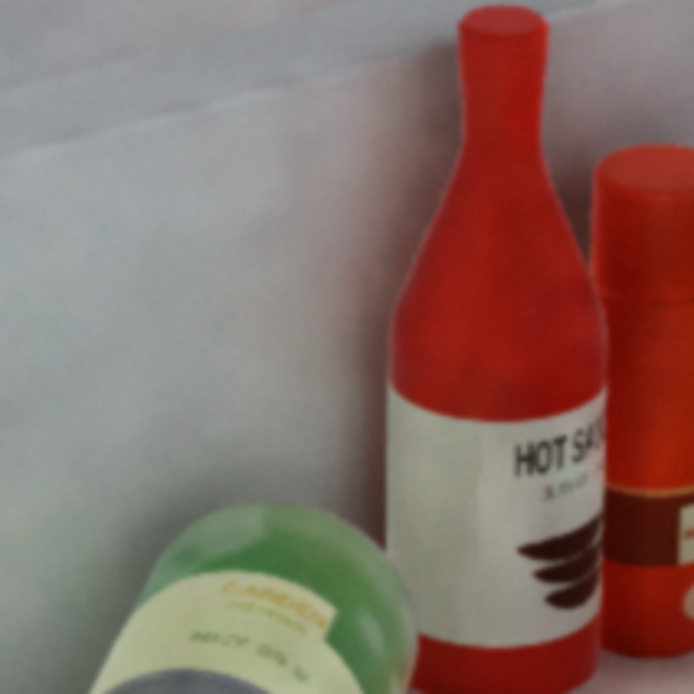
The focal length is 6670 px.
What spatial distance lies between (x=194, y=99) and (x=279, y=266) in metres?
0.033

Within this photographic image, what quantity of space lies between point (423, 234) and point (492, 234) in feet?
0.084

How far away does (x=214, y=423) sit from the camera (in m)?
1.004

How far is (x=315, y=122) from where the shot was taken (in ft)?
3.265

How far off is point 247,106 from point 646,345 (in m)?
0.074

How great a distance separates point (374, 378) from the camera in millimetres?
1020

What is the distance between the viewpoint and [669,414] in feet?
3.334

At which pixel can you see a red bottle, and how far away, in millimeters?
(535, 525), 1005 millimeters

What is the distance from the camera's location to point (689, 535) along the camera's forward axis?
3.366 ft

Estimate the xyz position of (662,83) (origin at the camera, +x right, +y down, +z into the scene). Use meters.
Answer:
(0.049, -0.041, 1.033)

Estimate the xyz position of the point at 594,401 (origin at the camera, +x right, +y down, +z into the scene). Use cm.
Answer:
(3.7, 0.8, 100.5)

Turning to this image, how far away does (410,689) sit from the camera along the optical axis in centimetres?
102.7

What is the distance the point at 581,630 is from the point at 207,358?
2.87 inches

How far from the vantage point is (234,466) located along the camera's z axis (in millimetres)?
1010

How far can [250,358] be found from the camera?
3.294 ft
